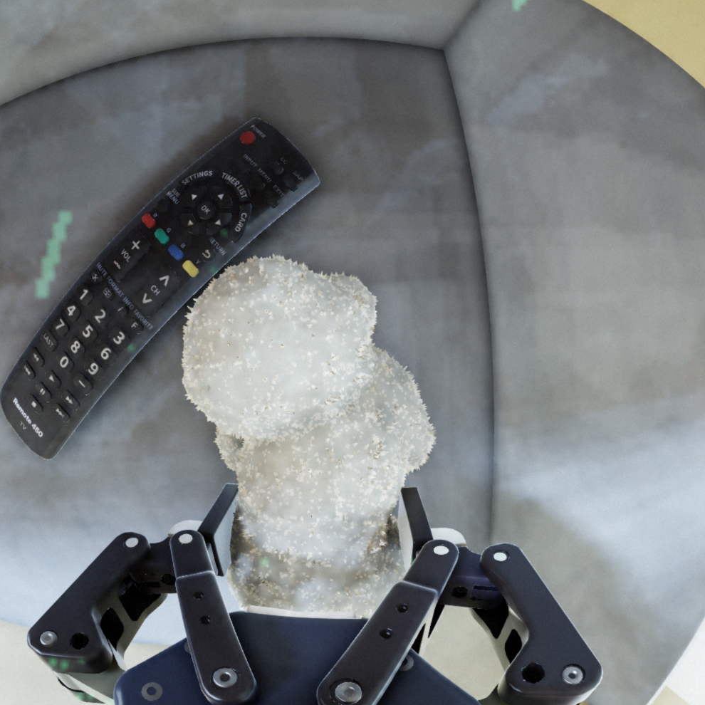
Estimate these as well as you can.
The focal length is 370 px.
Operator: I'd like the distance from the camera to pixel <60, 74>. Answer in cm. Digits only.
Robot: 13.3
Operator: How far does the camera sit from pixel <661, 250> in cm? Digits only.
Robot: 9.1
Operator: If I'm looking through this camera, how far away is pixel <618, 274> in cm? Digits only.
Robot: 11.3
